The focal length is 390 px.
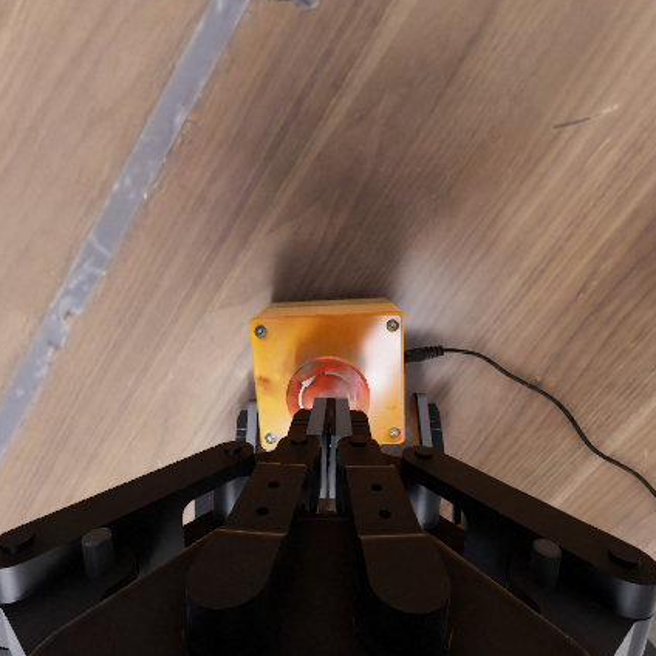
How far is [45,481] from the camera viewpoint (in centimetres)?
28.4

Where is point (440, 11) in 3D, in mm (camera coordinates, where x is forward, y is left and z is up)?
(227, -63, 173)

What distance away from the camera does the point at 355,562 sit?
6.9 cm

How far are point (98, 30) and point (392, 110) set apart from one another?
169mm

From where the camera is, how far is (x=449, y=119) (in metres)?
0.236

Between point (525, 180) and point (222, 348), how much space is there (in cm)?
21.7

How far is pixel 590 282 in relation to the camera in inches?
9.81

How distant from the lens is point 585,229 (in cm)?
24.4

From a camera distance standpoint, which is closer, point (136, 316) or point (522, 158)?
point (522, 158)

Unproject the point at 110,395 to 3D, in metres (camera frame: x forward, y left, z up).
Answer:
(0.271, 0.147, -0.047)

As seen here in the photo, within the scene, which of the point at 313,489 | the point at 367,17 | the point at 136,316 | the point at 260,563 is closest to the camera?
the point at 260,563

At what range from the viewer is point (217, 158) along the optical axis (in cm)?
24.3

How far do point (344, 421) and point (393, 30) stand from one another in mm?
222

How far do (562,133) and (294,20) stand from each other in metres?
0.166

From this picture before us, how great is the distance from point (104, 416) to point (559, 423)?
31.5cm

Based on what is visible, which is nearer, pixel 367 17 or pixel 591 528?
pixel 591 528

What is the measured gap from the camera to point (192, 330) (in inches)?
10.31

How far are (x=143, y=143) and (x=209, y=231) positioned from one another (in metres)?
0.061

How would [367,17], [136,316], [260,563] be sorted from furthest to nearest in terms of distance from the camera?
[136,316] > [367,17] > [260,563]

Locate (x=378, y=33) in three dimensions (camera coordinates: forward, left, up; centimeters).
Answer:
(23.0, -2.9, 16.3)

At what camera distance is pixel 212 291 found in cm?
25.7

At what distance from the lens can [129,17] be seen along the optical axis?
0.763ft
